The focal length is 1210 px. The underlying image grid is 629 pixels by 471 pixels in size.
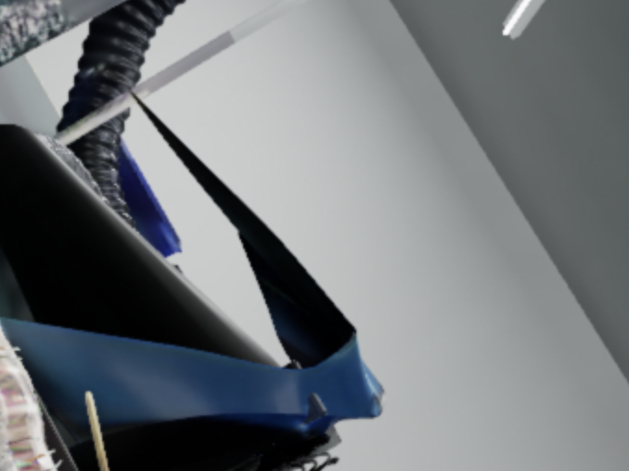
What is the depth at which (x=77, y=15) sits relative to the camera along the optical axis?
1.49 m

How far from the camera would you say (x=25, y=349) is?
0.68 metres

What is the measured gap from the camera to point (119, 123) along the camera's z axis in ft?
5.23

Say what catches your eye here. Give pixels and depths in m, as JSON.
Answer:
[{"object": "blue curved band", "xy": [212, 418], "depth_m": 0.719}]

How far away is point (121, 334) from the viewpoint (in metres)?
0.81

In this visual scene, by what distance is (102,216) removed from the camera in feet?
3.01

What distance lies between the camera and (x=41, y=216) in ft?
3.01

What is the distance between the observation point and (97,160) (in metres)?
1.55

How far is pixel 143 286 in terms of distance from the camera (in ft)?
2.77
